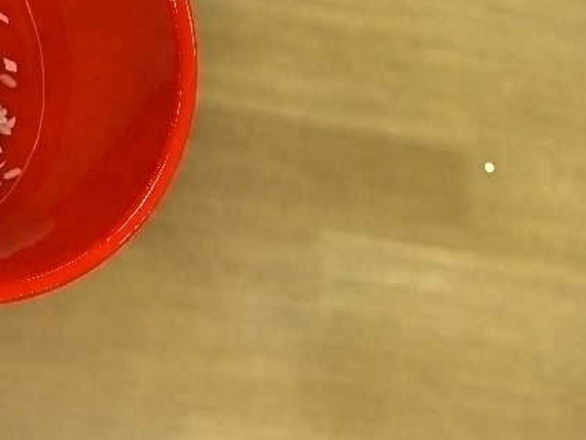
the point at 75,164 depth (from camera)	0.53 metres
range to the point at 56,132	0.54 metres
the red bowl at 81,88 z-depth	0.54 metres
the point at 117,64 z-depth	0.53 metres
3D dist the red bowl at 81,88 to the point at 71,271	0.06 metres
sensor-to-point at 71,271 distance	0.49 metres
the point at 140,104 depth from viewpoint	0.52 metres
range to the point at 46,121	0.54 metres
